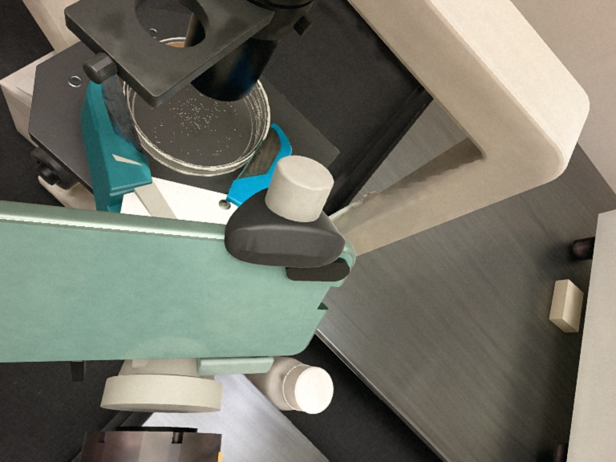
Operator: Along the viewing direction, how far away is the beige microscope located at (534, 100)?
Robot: ~14 cm
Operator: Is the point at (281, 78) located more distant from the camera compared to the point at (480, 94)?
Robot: yes
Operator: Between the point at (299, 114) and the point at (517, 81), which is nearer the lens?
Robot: the point at (517, 81)
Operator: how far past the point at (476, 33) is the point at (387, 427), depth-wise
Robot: ~41 cm
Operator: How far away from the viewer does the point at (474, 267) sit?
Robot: ~45 cm
